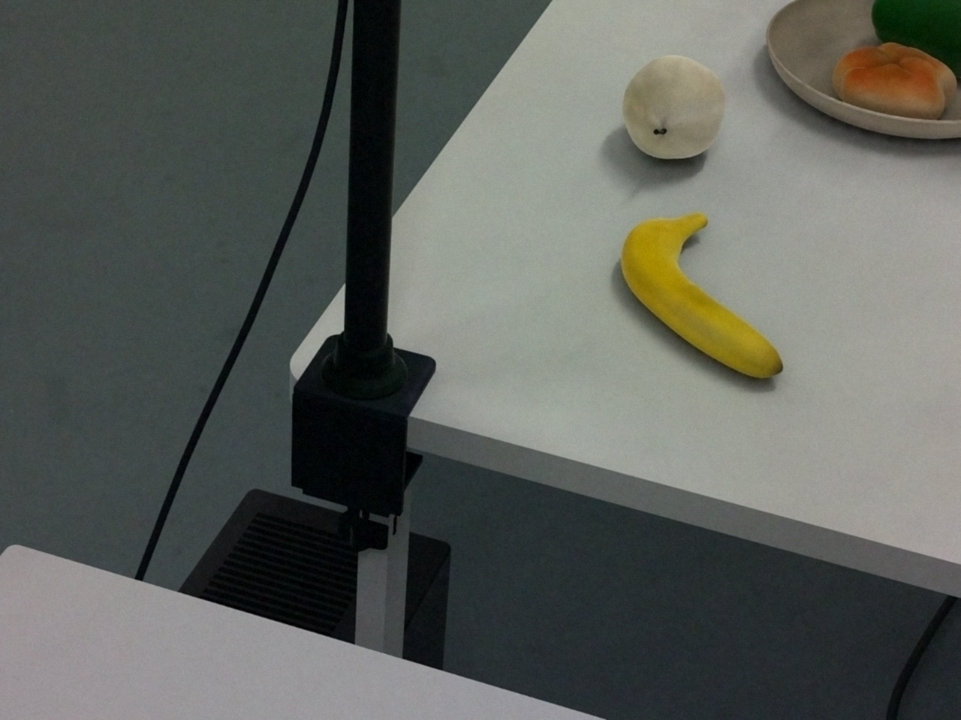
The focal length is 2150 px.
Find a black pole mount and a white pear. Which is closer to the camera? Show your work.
Black pole mount: pixel (390, 381), depth ≈ 133.7 cm
White pear: pixel (667, 85), depth ≈ 155.1 cm
Depths: 133.7 < 155.1
Closer to the camera: black pole mount
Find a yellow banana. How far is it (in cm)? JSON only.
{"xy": [658, 258], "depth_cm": 143.4}
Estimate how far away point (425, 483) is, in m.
2.452
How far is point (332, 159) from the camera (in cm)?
300.9
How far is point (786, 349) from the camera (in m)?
1.415
